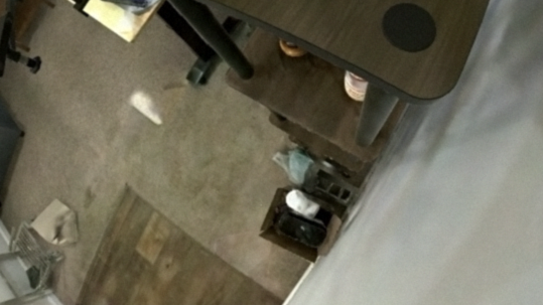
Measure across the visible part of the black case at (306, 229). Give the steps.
True size ≈ 21.9 cm
Edge pixels: (277, 217), (325, 237)
Apparent size = √((325 − 277)² + (237 − 217)²) = 52 px
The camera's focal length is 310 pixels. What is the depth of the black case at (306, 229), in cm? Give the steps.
Distance = focal length × true size / apparent size = 310 × 21.9 / 52 = 130.6 cm
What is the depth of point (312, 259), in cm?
127.7
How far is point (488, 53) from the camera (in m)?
0.508
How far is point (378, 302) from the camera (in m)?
0.370
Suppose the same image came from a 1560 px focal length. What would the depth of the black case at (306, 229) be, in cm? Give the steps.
Distance = focal length × true size / apparent size = 1560 × 21.9 / 52 = 657.0 cm
